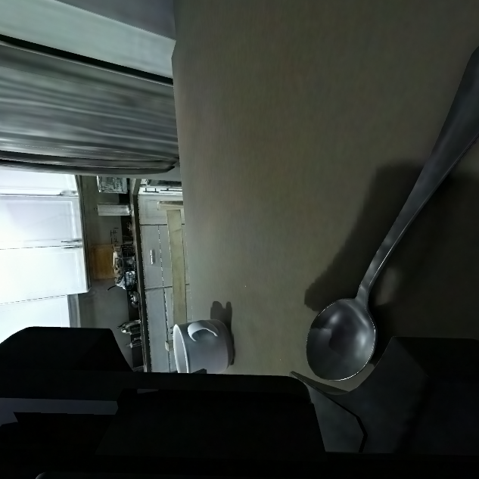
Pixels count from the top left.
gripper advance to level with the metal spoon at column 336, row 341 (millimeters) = 28
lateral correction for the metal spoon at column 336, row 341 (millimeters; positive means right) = 64
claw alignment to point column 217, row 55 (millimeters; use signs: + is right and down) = [-47, -257]
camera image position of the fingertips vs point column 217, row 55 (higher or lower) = lower
